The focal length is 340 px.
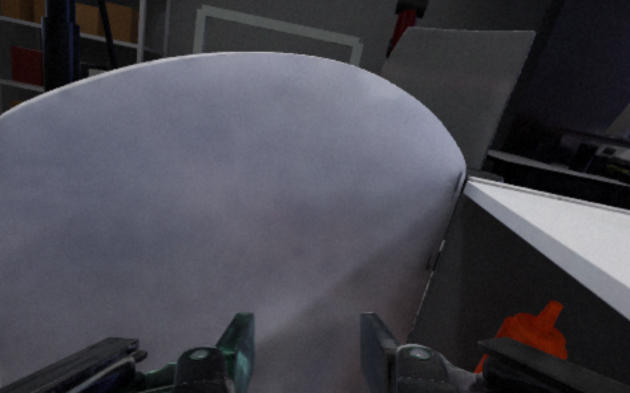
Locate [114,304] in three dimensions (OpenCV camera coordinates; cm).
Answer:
(-8.3, 4.5, 13.6)

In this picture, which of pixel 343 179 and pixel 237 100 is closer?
pixel 237 100

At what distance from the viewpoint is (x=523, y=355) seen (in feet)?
0.264

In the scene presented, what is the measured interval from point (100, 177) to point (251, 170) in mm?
58

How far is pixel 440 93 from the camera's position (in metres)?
1.083

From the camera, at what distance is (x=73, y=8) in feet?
0.640

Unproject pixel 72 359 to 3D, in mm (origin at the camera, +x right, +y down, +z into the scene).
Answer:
(-54, 36, 73)

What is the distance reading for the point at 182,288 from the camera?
0.496 feet

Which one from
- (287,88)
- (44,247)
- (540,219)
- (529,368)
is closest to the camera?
(529,368)

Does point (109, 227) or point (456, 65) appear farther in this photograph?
point (456, 65)

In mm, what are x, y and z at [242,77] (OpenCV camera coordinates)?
(-29, -47, 132)

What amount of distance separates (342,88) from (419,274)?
0.160 metres

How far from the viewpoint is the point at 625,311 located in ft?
0.364

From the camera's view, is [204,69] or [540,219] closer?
[204,69]

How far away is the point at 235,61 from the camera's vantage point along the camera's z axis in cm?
12.8

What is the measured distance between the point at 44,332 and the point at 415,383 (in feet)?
0.449

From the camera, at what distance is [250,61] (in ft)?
0.431

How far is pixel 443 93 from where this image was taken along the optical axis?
1079 millimetres

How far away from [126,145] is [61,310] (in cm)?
6.9

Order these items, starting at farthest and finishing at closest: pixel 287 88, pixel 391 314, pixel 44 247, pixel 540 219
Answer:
pixel 391 314
pixel 540 219
pixel 287 88
pixel 44 247

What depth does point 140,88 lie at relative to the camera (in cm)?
11.4

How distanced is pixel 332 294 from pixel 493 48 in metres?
1.036

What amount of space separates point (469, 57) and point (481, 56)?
0.106 ft
